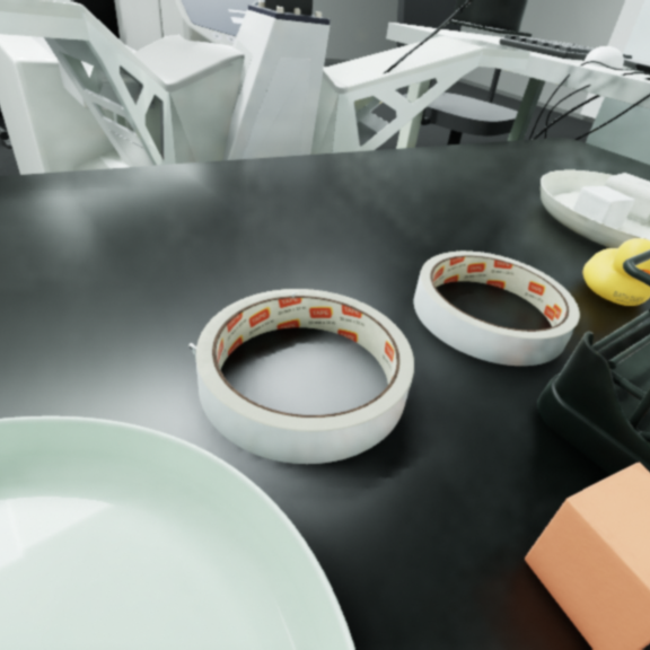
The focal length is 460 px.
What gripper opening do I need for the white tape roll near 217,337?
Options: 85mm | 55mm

85mm

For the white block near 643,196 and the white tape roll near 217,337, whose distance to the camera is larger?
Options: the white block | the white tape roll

the white block

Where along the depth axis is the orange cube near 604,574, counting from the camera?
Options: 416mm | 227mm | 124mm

124mm

